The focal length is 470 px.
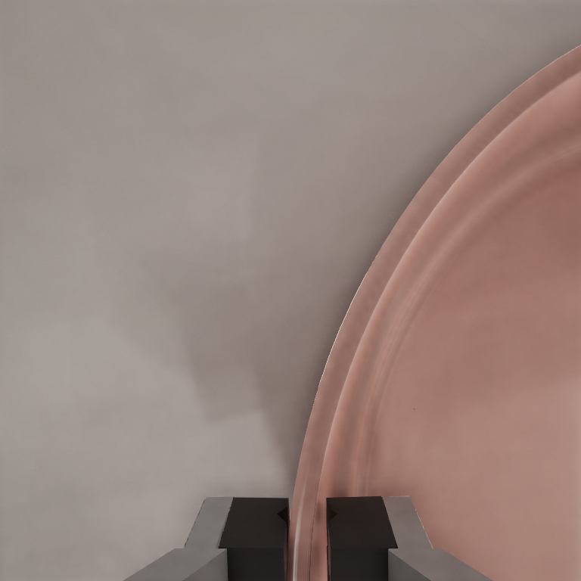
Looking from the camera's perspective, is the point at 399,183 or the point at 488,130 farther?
the point at 399,183

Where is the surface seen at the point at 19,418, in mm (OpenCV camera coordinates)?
(-59, 28, 101)

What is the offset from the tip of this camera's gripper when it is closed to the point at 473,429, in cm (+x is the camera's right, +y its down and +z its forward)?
(3.7, -1.3, 1.7)

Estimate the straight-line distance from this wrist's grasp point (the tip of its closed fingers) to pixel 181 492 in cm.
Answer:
3.6

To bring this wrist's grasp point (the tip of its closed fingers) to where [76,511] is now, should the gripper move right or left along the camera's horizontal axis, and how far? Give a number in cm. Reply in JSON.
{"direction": "left", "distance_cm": 5.1}

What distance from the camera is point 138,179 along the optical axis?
0.333 feet

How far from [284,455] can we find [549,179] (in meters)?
0.086

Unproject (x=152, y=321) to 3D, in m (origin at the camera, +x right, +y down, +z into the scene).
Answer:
(-0.031, 0.007, 0.104)

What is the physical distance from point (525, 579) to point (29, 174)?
5.62 inches

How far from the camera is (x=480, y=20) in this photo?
0.366 ft

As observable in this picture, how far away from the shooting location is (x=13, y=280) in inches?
3.89

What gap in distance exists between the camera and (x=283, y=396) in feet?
0.362

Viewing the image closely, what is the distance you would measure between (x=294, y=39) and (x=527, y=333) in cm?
8.4

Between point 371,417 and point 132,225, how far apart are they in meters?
0.065

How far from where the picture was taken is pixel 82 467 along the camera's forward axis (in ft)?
0.341

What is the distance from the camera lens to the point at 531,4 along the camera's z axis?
11.3 cm

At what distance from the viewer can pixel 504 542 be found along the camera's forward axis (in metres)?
0.107

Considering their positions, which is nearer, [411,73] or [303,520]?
[303,520]

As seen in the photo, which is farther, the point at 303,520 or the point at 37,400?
the point at 37,400

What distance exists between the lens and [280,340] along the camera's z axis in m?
0.109

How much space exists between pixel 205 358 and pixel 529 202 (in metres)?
0.080

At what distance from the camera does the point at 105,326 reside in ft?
0.336

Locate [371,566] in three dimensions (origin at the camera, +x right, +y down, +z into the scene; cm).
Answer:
(1.1, 3.9, 6.6)

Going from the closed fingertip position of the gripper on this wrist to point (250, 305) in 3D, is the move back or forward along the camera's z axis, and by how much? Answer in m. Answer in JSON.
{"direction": "forward", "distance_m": 0.022}

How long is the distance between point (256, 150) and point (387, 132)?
31 millimetres
